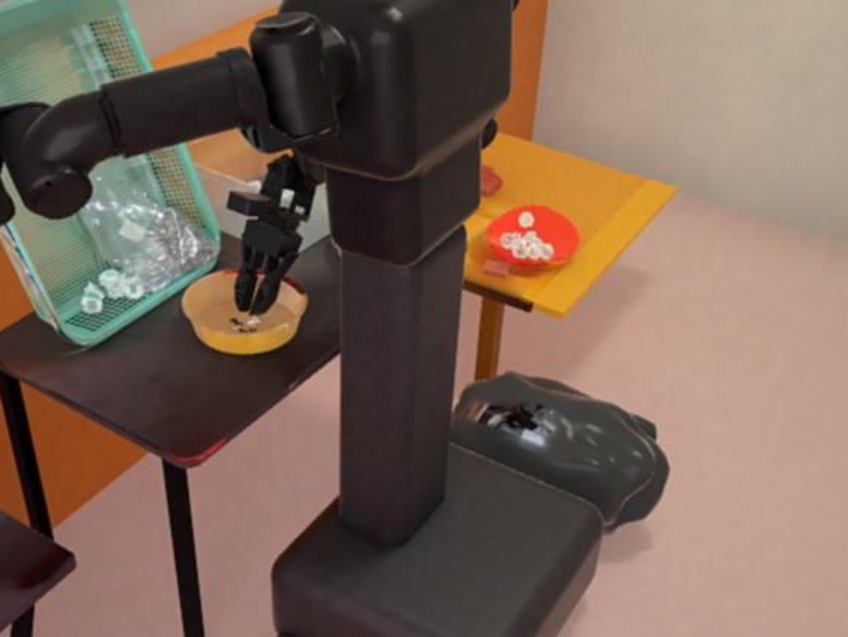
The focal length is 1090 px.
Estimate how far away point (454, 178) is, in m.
1.549
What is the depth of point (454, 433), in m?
2.246
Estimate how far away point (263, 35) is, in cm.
125.2
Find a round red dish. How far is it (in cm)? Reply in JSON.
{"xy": [545, 217], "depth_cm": 262.6}
